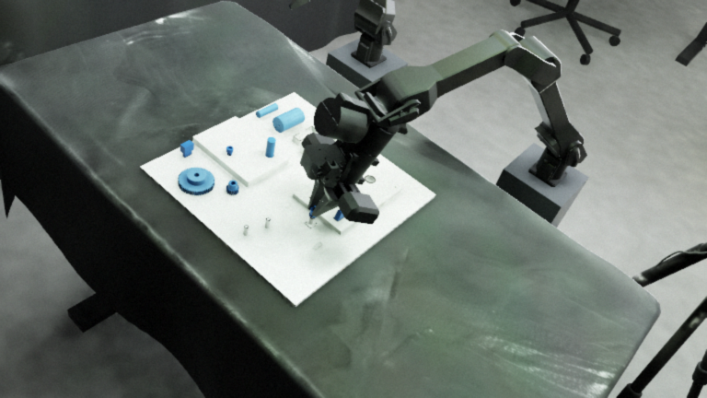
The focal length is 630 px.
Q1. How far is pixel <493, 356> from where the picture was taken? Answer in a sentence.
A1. In camera coordinates, pixel <493, 356> has a depth of 38.3 in.

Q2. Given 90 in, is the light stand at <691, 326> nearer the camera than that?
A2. Yes

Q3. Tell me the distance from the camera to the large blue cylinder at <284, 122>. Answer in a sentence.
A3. The distance between the camera and the large blue cylinder at <284, 122> comes out to 47.8 in.

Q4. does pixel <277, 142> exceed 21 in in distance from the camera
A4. Yes

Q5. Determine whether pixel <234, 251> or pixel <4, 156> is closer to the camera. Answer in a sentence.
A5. Between pixel <4, 156> and pixel <234, 251>, the nearer to the camera turns out to be pixel <234, 251>.

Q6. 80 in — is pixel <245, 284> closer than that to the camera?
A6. Yes

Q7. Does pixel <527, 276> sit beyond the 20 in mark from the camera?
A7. Yes

